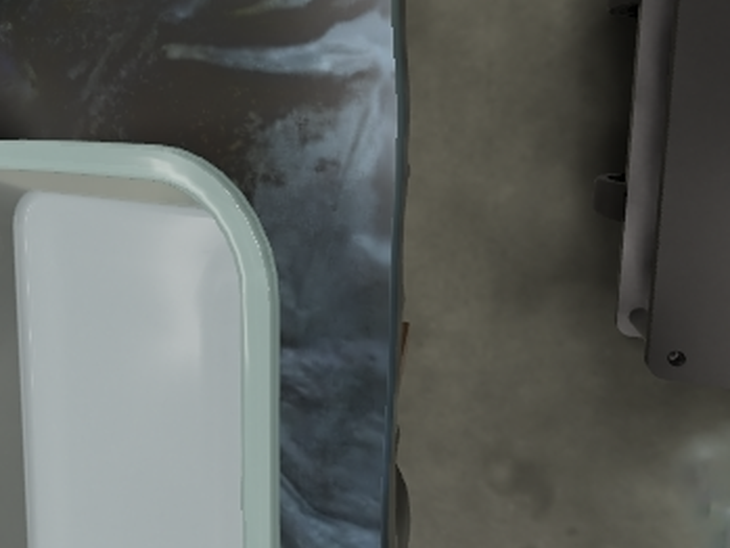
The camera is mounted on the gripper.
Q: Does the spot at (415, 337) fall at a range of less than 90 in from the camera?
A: Yep
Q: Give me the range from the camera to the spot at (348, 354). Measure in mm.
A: 208 mm
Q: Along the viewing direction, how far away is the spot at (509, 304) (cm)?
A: 91.7 cm
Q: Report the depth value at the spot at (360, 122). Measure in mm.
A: 183 mm
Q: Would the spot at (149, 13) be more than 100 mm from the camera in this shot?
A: Yep
